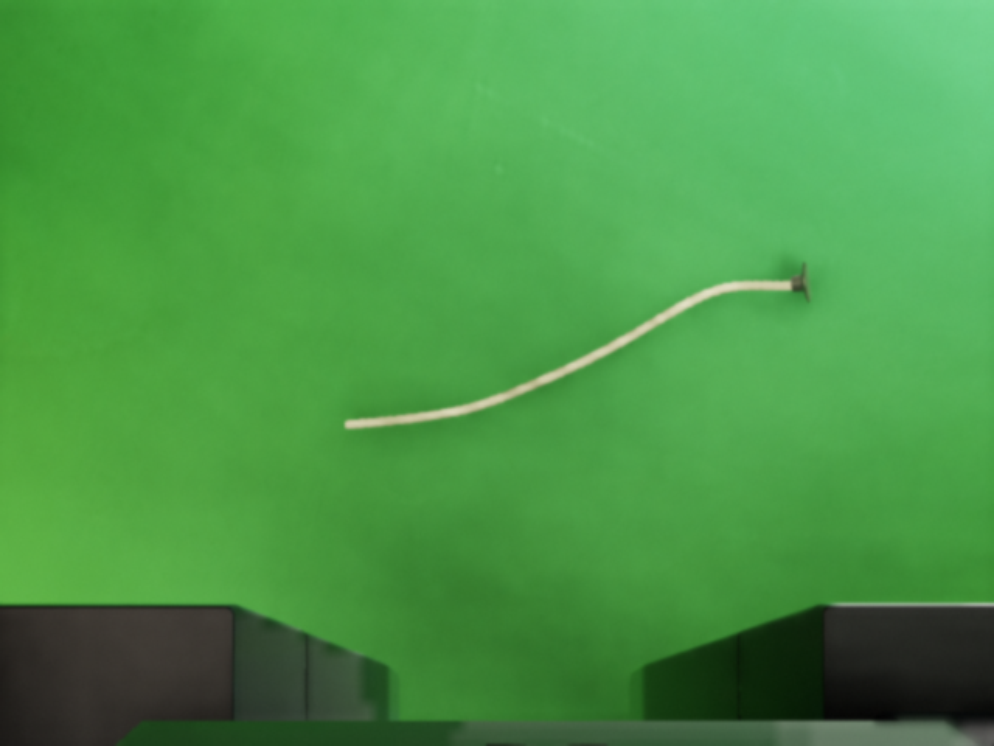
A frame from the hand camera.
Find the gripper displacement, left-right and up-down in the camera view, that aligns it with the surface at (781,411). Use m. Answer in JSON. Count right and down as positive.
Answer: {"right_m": 0.069, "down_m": -0.045}
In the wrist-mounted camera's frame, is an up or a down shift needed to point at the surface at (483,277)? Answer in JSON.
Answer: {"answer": "up"}
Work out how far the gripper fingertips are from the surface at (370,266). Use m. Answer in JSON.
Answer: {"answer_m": 0.133}
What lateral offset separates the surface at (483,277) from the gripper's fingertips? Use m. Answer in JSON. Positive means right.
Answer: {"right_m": -0.006}
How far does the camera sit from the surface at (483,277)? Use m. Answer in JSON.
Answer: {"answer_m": 0.249}
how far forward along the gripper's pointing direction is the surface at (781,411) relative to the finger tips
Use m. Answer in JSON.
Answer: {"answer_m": 0.087}
